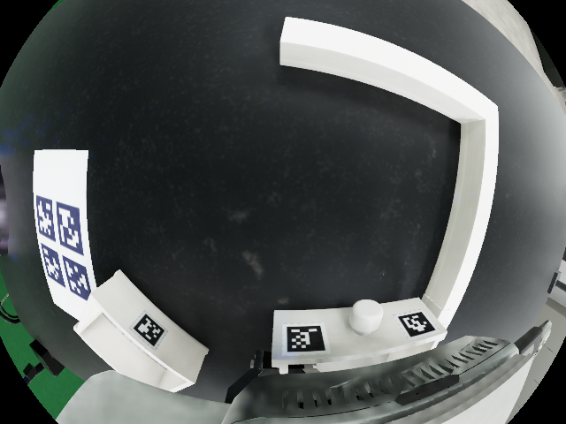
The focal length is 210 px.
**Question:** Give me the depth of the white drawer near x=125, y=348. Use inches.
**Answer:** 5.6 inches

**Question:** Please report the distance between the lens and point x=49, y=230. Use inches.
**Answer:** 5.2 inches

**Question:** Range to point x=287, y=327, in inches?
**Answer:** 4.5 inches

